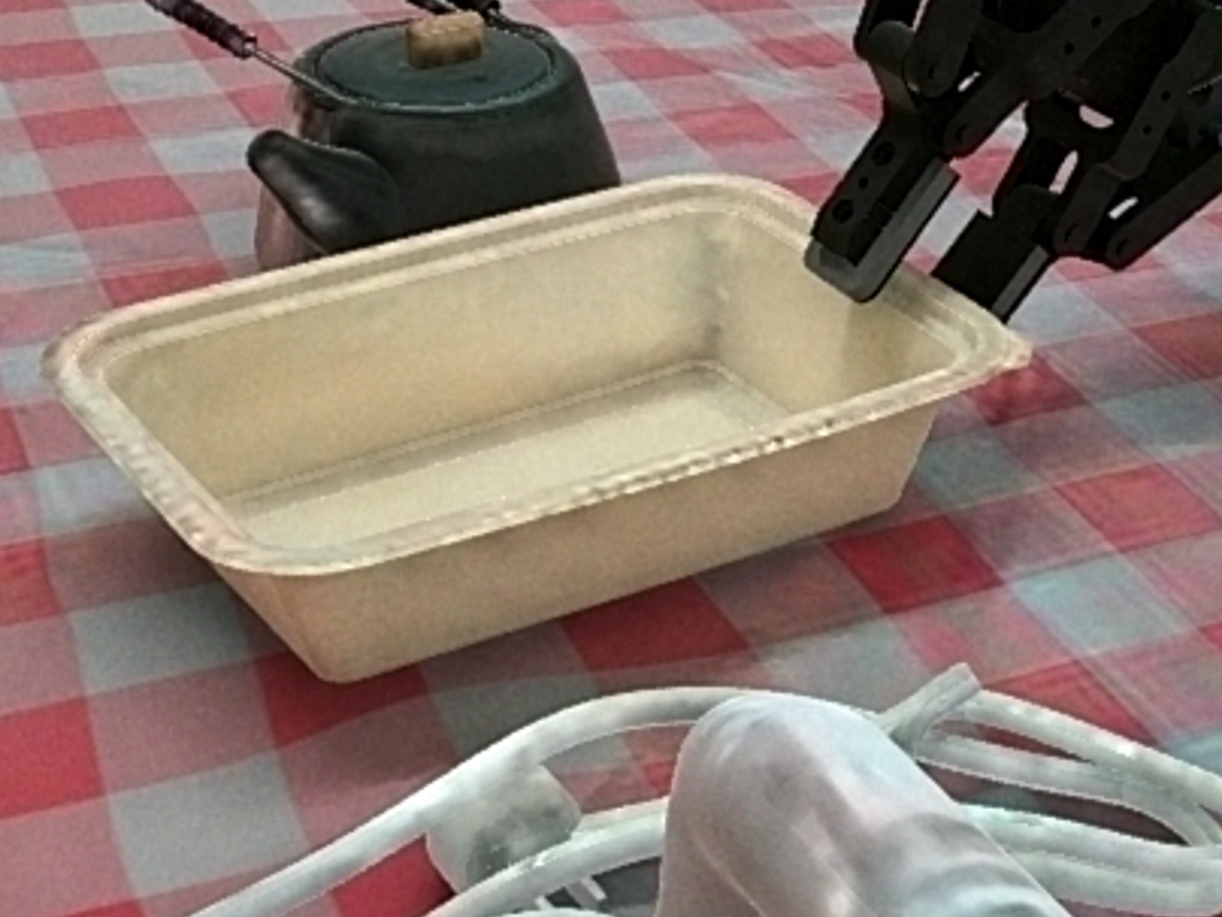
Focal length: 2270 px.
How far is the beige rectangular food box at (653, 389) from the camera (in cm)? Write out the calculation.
Real size ≈ 18.6 cm
Edge pixels: (160, 513), (979, 308)
Apparent size = sqrt((979 - 160)^2 + (513 - 308)^2) = 844 px
Distance = focal length * real size / apparent size = 2270 * 18.6 / 844 = 50.0 cm
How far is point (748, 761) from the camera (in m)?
0.30
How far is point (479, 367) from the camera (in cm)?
53.9
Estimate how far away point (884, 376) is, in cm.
52.9
